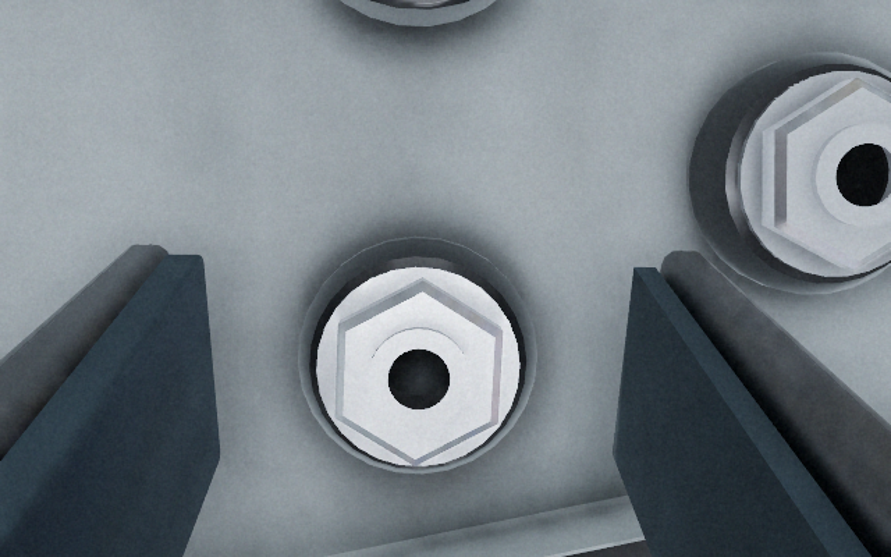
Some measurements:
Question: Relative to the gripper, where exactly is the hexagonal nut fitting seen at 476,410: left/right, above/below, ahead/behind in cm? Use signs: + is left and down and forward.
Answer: (-0.7, +1.2, +1.1)

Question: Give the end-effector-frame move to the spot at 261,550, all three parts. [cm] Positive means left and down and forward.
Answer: (+2.1, +3.8, +1.9)

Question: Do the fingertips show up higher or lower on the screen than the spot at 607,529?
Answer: higher

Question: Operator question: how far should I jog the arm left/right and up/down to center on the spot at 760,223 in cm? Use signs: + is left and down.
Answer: (-4.0, -0.6)

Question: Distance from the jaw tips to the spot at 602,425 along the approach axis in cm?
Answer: 2.4

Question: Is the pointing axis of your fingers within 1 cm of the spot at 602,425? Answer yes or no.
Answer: no

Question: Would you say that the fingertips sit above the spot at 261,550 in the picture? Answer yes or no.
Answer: yes

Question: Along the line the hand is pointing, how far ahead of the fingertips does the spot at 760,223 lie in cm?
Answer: 2.1

